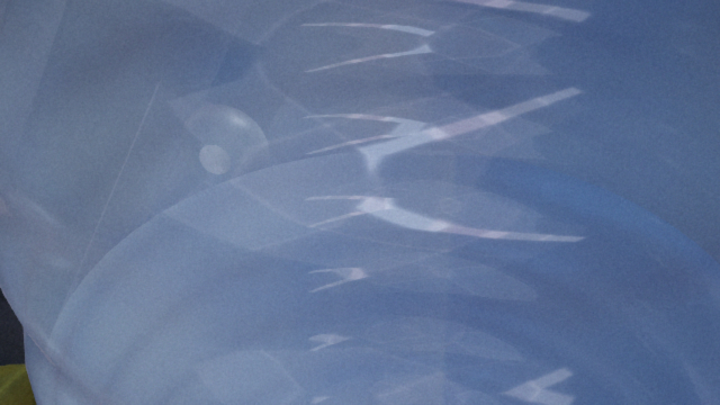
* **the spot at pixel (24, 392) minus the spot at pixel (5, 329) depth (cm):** -6.0
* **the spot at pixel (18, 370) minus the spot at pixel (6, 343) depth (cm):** -6.3
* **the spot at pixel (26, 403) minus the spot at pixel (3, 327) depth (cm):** -6.0
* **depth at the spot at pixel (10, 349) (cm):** 15.0
